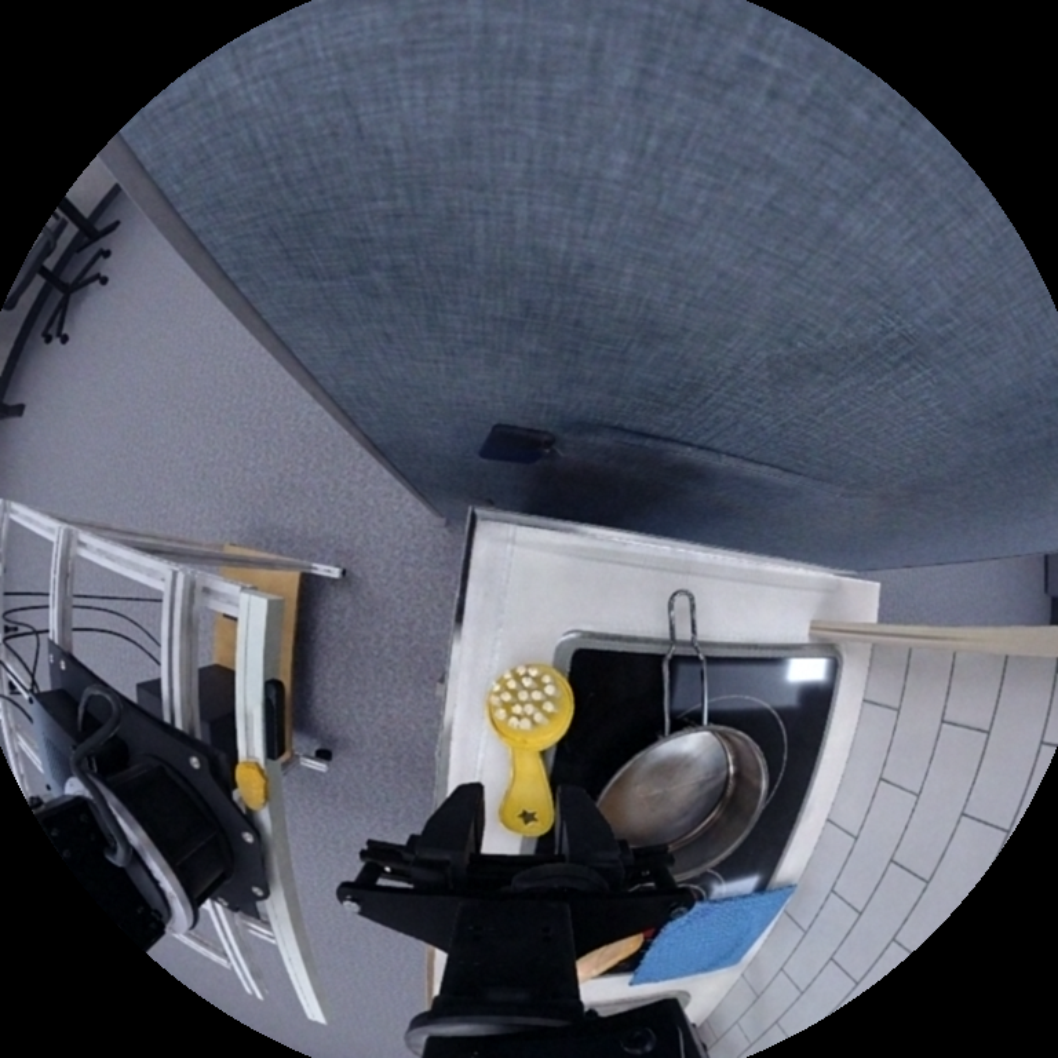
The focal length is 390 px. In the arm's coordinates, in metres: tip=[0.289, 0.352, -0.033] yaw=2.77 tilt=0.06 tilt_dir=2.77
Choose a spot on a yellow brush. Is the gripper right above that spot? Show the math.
Yellow brush: pixel (532, 700)
Going straight down, the gripper lands at: (516, 767)
Offset right in the image: about 0.008 m
Offset up in the image: about 0.038 m
Image right, in the arm's axes = (cos(yaw), sin(yaw)) = (cos(2.77), sin(2.77)) = (-0.932, 0.363)
Image up, in the arm's axes = (-sin(yaw), cos(yaw)) = (-0.363, -0.932)
Move = offset right * image right + offset up * image up = 0.008 * (-0.932, 0.363) + 0.038 * (-0.363, -0.932) = (-0.021, -0.033) m
Goal = tip + move = (0.289, 0.352) + (-0.021, -0.033) = (0.268, 0.319) m
Length of the move = sqrt((-0.021)^2 + (-0.033)^2) = 0.039 m
Lined up (within 0.02 m)? 0.039 >= 0.02, so no
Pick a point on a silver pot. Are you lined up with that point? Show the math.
Silver pot: pixel (657, 790)
Going straight down, the gripper lands at: (516, 767)
Offset right in the image: about 0.075 m
Offset up in the image: about -0.022 m
Image right, in the arm's axes = (cos(yaw), sin(yaw)) = (cos(2.77), sin(2.77)) = (-0.932, 0.363)
Image up, in the arm's axes = (-sin(yaw), cos(yaw)) = (-0.363, -0.932)
Move = offset right * image right + offset up * image up = 0.075 * (-0.932, 0.363) + (-0.022) * (-0.363, -0.932) = (-0.062, 0.048) m
Goal = tip + move = (0.289, 0.352) + (-0.062, 0.048) = (0.227, 0.400) m
Length of the move = sqrt((-0.062)^2 + 0.048^2) = 0.078 m
Lined up (within 0.02 m)? 0.078 >= 0.02, so no
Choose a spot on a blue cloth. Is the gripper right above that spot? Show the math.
Blue cloth: pixel (700, 933)
Going straight down, the gripper lands at: (516, 767)
Offset right in the image: about 0.128 m
Offset up in the image: about -0.172 m
Image right, in the arm's axes = (cos(yaw), sin(yaw)) = (cos(2.77), sin(2.77)) = (-0.932, 0.363)
Image up, in the arm's axes = (-sin(yaw), cos(yaw)) = (-0.363, -0.932)
Move = offset right * image right + offset up * image up = 0.128 * (-0.932, 0.363) + (-0.172) * (-0.363, -0.932) = (-0.057, 0.207) m
Goal = tip + move = (0.289, 0.352) + (-0.057, 0.207) = (0.232, 0.559) m
Length of the move = sqrt((-0.057)^2 + 0.207^2) = 0.215 m
Lined up (within 0.02 m)? 0.215 >= 0.02, so no
